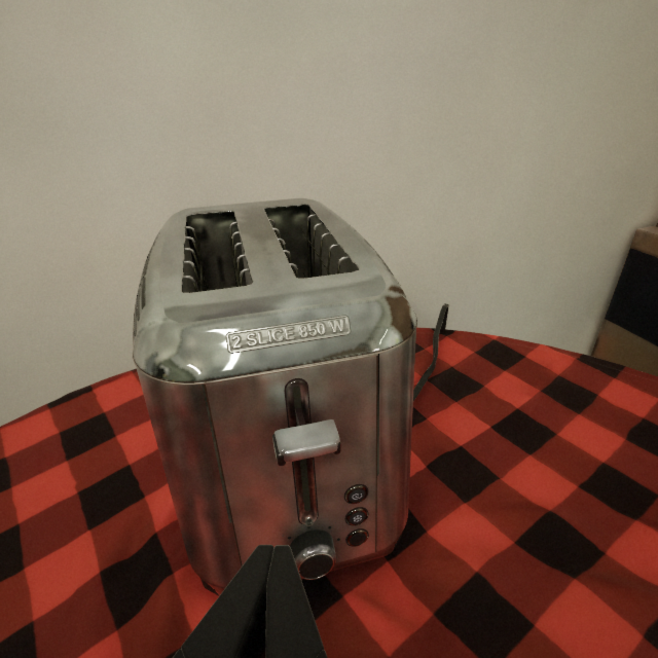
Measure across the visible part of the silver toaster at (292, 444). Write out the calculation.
Actual size ≈ 25.3 cm
Edges: (251, 202), (316, 578)
Apparent size = sqrt((316 - 251)^2 + (578 - 202)^2) = 382 px
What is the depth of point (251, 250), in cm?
26.1
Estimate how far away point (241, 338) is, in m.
0.19
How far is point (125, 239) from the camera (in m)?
0.49
